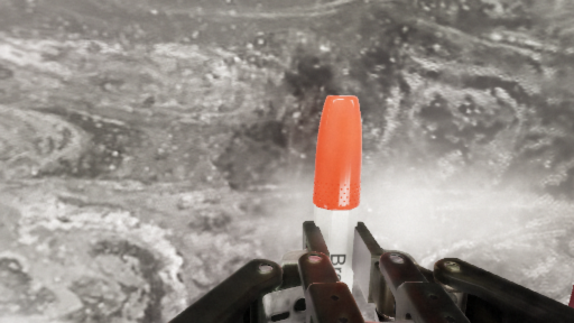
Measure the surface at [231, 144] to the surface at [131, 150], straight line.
55 mm
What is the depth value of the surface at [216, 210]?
196 mm
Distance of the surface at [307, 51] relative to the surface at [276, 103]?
33 mm
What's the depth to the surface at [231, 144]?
188 mm
